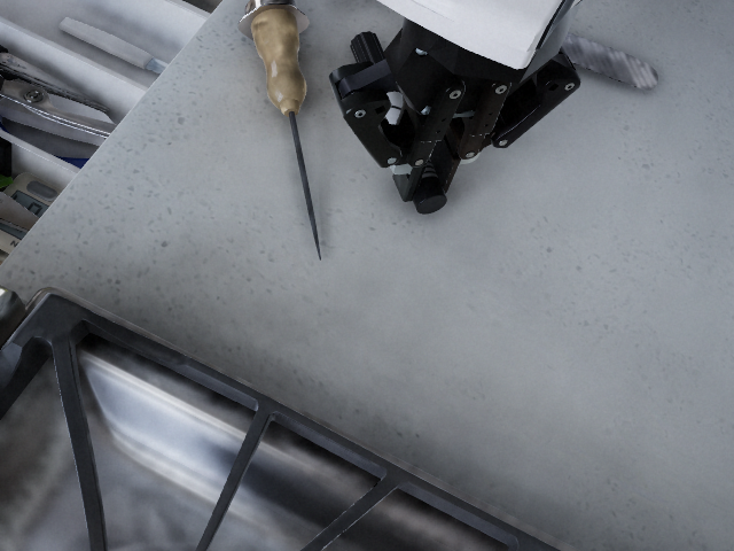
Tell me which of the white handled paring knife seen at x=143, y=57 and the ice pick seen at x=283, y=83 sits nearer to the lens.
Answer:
the ice pick
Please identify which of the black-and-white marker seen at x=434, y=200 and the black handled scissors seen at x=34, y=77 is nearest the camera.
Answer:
the black-and-white marker
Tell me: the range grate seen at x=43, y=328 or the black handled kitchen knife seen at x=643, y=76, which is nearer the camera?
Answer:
the range grate
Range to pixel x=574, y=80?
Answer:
39.2 cm
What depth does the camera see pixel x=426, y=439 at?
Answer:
40.0 cm
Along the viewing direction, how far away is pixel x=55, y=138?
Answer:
63.1 cm
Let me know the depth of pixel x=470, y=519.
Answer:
34.6 cm
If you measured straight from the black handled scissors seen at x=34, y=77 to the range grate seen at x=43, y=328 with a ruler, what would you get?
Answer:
35.6 cm
